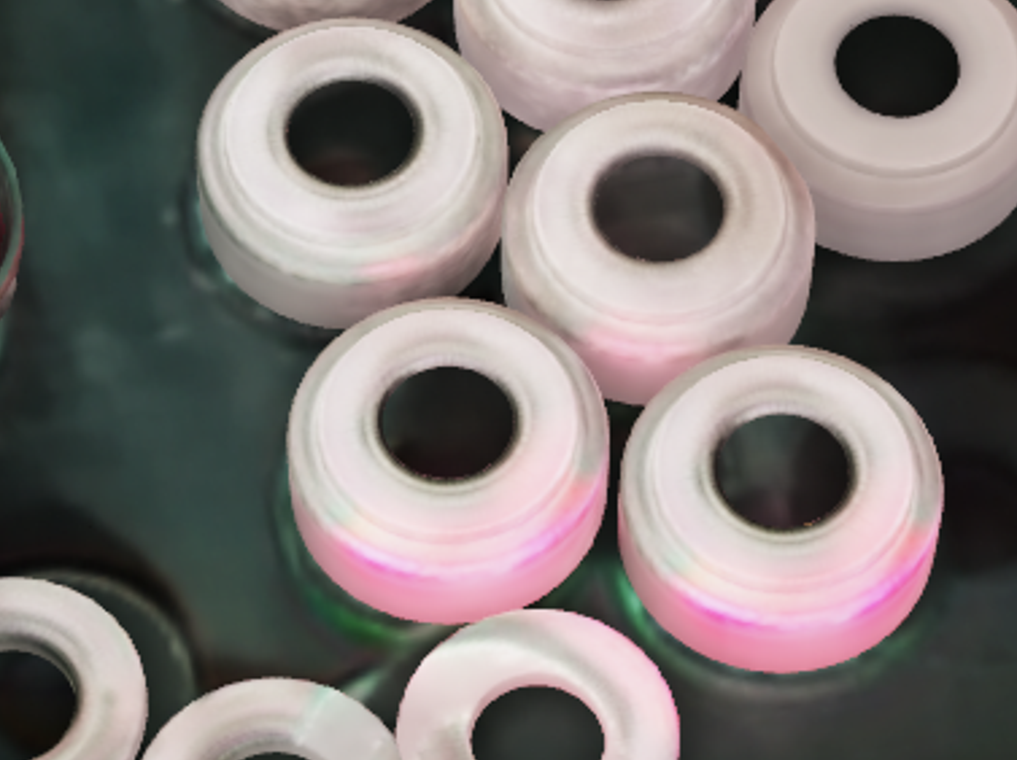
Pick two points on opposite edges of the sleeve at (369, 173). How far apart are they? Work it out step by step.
Real span ~ 6.7 cm
Opposite edges: (197, 173), (506, 173)
Span in the image = 506 - 197 = 309 px
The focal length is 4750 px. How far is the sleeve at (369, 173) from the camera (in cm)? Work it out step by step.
Distance = focal length * real span / span in the image = 4750 * 6.7 / 309 = 103.0 cm
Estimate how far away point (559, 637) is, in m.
1.00
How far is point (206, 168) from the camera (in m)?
1.04
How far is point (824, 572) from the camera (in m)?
0.99
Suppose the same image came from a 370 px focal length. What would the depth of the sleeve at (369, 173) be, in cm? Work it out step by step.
Distance = focal length * real span / span in the image = 370 * 6.7 / 309 = 8.0 cm
